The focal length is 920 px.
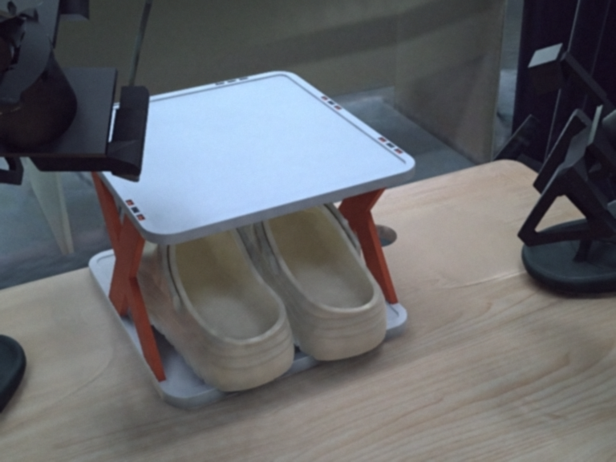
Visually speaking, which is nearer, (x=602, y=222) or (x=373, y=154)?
(x=602, y=222)

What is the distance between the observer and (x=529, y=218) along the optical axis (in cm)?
75.1

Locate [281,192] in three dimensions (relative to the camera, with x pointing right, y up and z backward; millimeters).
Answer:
(-22, 31, -739)

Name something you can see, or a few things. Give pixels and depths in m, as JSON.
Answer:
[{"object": "white shoe rack", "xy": [218, 154], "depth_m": 0.800}]

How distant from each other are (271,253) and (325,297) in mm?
63

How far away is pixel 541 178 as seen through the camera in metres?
0.835

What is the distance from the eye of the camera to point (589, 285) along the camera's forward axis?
0.891 m

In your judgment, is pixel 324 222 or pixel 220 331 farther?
pixel 324 222

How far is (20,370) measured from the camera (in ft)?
2.601

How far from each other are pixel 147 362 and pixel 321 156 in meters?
0.235

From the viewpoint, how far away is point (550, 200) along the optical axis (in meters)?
0.728

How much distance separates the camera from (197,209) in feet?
2.355

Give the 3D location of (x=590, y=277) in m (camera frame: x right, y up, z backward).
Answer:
(0.274, -0.045, -0.894)

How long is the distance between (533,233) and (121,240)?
1.121ft

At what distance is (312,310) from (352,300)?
2.19 inches

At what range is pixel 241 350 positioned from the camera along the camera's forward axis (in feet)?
2.463

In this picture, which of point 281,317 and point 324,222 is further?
point 324,222

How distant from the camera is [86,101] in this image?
2.010 ft
